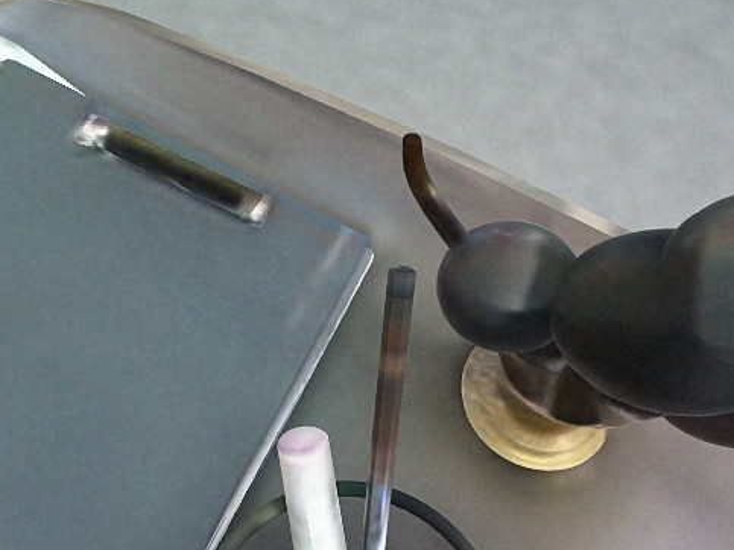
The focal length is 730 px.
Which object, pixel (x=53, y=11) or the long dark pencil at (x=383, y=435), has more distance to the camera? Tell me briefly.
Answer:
Pixel (x=53, y=11), I'd say.
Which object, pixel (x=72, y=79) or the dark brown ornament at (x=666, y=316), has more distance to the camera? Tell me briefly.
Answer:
Pixel (x=72, y=79), I'd say.
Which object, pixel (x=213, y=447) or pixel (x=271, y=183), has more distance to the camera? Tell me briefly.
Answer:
Pixel (x=271, y=183), I'd say.
